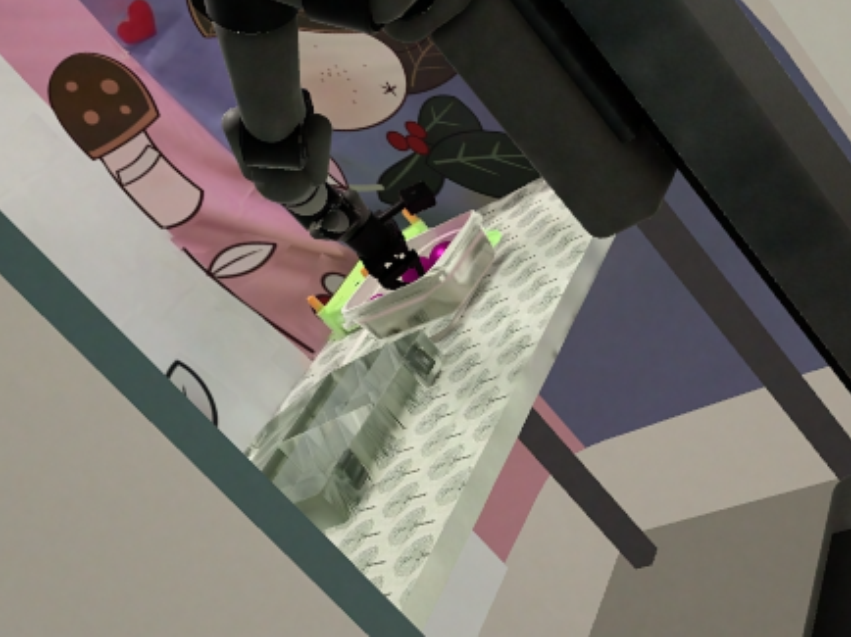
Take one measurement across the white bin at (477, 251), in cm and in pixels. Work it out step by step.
True size ~ 23.8 cm
Opposite edges: (343, 316), (493, 247)
Apparent size = sqrt((493 - 343)**2 + (316 - 247)**2) = 165 px
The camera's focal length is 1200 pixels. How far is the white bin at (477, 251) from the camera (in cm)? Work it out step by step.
Depth = focal length * true size / apparent size = 1200 * 23.8 / 165 = 173.1 cm
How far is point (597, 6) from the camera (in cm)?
111.3
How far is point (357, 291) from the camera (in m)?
1.76
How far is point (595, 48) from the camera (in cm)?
115.1
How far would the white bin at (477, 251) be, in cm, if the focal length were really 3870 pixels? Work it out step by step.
Depth = focal length * true size / apparent size = 3870 * 23.8 / 165 = 558.2 cm
